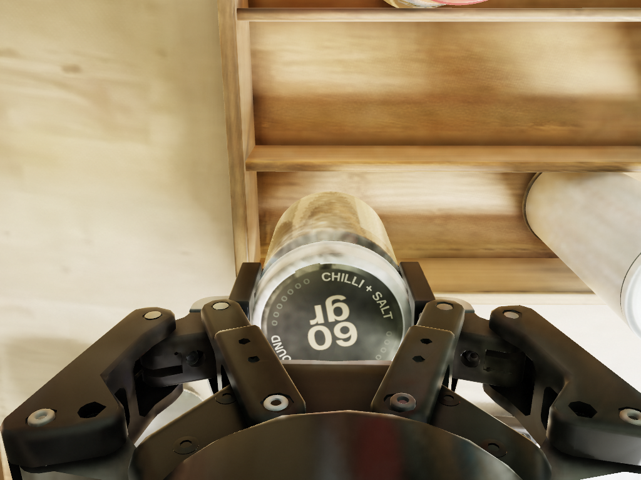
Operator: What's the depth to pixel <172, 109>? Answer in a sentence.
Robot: I'd say 29 centimetres.
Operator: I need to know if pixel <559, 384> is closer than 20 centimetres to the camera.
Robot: yes
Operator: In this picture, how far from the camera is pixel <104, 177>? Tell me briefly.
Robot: Depth: 30 centimetres.
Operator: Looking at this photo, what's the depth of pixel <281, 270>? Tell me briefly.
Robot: Roughly 17 centimetres from the viewpoint.
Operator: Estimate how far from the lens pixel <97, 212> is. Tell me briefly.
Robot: Approximately 31 centimetres.
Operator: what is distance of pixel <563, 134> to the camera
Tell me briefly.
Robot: Somewhere near 28 centimetres.
